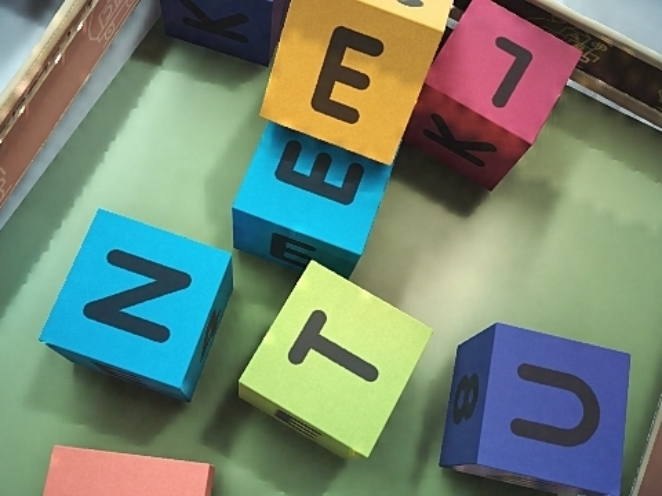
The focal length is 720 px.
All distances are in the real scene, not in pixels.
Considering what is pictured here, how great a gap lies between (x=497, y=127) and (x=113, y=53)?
0.173m

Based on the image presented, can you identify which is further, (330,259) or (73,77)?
(73,77)

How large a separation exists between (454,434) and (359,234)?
0.085 meters

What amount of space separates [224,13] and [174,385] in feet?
0.513

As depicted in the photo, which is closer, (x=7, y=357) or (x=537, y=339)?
(x=537, y=339)

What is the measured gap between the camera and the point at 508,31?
0.291 m

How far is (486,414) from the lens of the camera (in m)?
0.244

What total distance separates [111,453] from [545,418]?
0.471 ft

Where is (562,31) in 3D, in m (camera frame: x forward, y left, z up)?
(0.318, -0.101, 0.095)

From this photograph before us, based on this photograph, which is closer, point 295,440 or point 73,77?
point 295,440

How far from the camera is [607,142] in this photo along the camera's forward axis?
1.105 feet

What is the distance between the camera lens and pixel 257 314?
0.293 meters

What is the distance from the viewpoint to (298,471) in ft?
0.908

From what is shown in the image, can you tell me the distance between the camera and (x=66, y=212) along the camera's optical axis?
296mm

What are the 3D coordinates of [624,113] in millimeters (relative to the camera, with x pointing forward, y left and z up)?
(343, -138, 63)

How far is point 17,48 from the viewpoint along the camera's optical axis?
318mm

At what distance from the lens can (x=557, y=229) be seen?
321 mm
